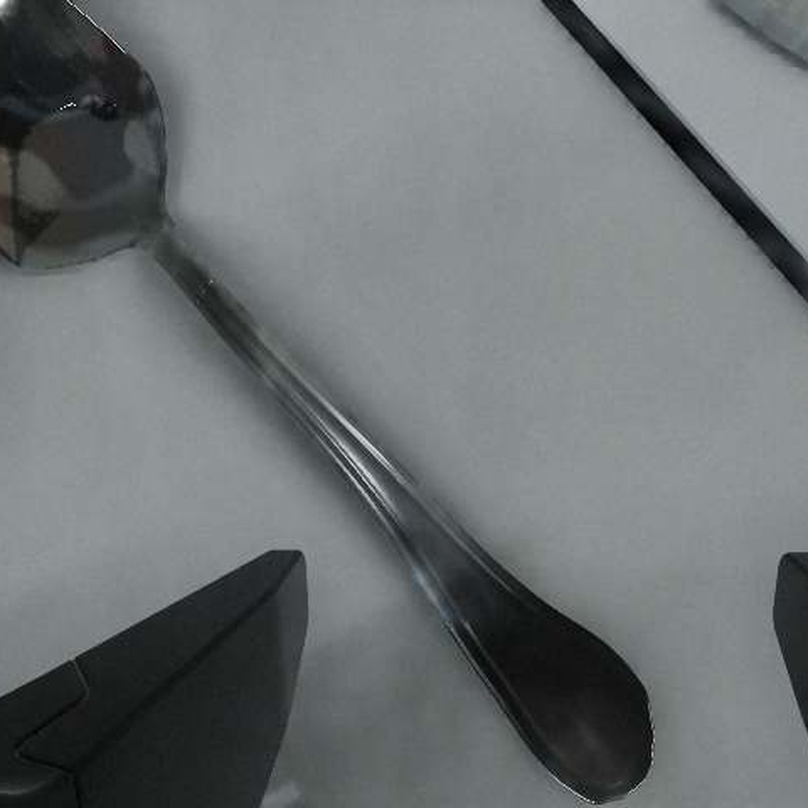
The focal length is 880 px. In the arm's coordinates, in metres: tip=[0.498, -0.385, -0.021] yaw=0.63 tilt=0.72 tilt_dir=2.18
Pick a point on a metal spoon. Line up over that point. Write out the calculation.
Metal spoon: pixel (88, 123)
Where the gripper would land: (524, 639)
Gap right in the image ≈ -0.092 m
Gap up in the image ≈ 0.107 m
Image right, in the arm's axes = (cos(yaw), sin(yaw)) = (cos(0.63), sin(0.63)) = (0.808, 0.589)
Image up, in the arm's axes = (-sin(yaw), cos(yaw)) = (-0.589, 0.808)
Move = gap right * image right + gap up * image up = -0.092 * (0.808, 0.589) + 0.107 * (-0.589, 0.808) = (-0.137, 0.032) m
New position = tip + move = (0.498, -0.385) + (-0.137, 0.032) = (0.361, -0.353) m
Length of the move = sqrt((-0.137)^2 + 0.032^2) = 0.141 m
Already lined up (within 0.02 m)? 0.141 >= 0.02, so no
